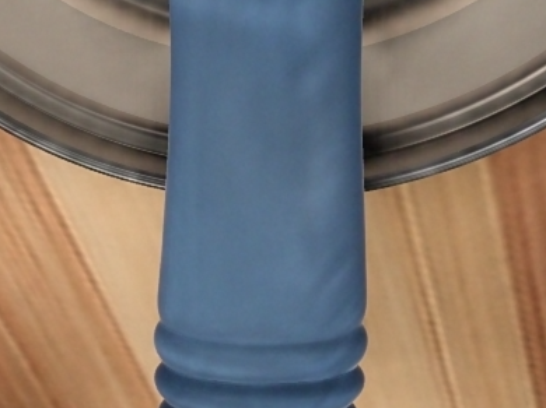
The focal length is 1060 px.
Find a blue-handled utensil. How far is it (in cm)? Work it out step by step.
Location: (258, 165)
Endpoints: (159, 269), (366, 269)
Apparent size = 366 - 159 = 207 px
True size: about 2.1 cm
Depth = focal length * true size / apparent size = 1060 * 2.1 / 207 = 10.8 cm
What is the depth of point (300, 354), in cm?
10.8
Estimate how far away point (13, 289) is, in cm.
16.2
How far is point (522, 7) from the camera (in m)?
0.116
